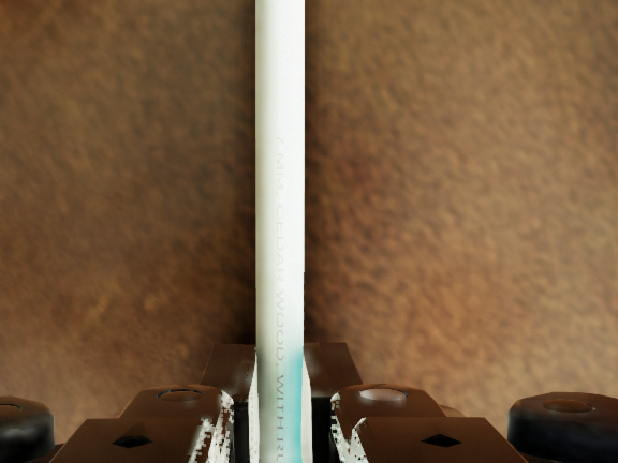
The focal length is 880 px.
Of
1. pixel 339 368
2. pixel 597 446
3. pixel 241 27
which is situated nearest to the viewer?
pixel 597 446

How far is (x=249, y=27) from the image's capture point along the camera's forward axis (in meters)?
0.14

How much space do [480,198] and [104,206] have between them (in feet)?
0.20

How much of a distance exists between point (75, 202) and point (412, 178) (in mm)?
56

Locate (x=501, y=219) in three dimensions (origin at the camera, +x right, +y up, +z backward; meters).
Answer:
(0.032, 0.002, -0.147)

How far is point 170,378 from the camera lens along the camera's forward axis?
0.15 meters

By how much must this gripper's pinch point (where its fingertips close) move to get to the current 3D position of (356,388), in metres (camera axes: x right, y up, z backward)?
(0.010, 0.011, 0.042)

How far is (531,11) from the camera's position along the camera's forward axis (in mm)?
145

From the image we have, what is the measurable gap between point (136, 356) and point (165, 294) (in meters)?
0.01

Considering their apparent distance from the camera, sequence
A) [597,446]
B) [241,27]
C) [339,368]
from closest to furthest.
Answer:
[597,446], [339,368], [241,27]

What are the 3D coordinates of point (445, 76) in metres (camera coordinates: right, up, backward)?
(0.022, 0.025, -0.145)

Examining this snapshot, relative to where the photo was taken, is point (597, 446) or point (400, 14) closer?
point (597, 446)

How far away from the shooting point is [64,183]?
0.473ft

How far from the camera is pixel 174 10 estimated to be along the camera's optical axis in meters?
0.14

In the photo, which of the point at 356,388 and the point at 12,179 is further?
the point at 12,179

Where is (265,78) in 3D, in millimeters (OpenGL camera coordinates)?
(-6, 23, -131)

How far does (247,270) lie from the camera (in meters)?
0.15

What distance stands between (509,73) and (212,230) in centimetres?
5.5

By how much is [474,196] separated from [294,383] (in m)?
0.04

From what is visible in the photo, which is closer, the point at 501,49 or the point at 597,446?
the point at 597,446

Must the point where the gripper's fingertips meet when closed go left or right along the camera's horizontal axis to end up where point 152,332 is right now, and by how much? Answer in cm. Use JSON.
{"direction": "left", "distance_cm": 2.1}

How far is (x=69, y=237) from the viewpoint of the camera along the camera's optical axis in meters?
0.14

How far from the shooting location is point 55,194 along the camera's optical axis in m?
0.14

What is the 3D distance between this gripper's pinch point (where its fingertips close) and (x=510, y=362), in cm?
3.9

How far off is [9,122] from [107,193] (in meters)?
0.02

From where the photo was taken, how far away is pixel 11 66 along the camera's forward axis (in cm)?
14.2
